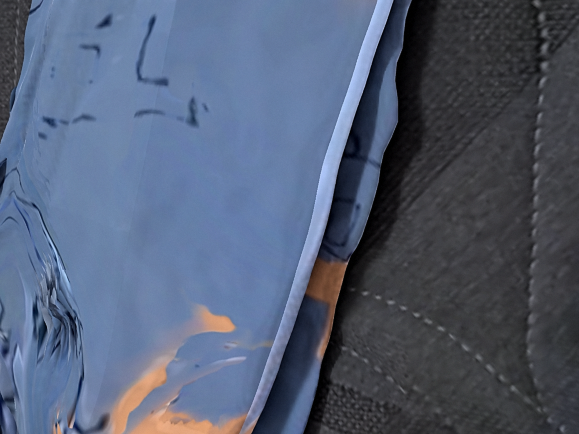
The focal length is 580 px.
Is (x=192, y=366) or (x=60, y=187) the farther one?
(x=60, y=187)

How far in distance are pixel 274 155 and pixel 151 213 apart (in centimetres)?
4.6

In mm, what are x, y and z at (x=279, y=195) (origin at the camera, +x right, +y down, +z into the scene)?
(-3, -7, 184)

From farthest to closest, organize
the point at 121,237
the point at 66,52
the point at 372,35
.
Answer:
the point at 66,52 → the point at 121,237 → the point at 372,35

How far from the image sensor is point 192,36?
19.0 centimetres

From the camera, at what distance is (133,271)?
19.7cm

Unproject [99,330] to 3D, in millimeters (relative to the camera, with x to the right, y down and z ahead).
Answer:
(-65, 39, 201)

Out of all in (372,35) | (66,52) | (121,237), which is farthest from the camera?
(66,52)

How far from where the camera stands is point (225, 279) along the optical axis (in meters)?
0.190

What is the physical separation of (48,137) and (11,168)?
0.026 metres

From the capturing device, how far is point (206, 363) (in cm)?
19.2

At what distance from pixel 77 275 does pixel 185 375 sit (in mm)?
55

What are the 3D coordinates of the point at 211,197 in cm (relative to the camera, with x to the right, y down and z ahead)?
(-2.5, -0.6, 19.0)

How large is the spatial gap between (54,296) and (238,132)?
0.316 ft

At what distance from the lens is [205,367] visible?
0.192m

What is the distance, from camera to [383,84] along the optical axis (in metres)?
0.183

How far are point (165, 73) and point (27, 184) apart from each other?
7.7 centimetres

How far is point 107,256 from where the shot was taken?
0.656 feet

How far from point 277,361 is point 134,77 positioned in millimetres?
108

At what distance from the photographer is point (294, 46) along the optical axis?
0.597 feet

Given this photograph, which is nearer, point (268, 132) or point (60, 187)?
point (268, 132)

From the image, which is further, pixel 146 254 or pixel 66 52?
pixel 66 52

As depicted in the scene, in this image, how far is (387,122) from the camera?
18.5 centimetres
